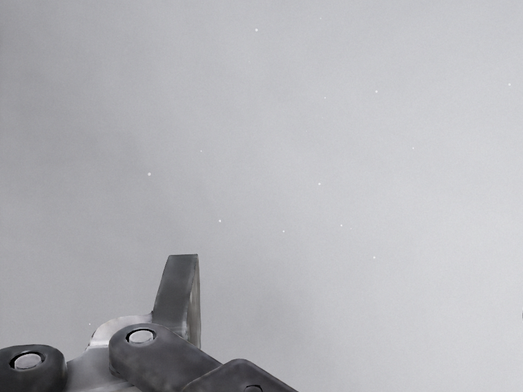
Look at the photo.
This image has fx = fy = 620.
The distance separating the spot at pixel (123,30) from the fingertips is 8.7 inches.
The gap between the jaw tips and the spot at pixel (214,7) is about 8.2 inches.
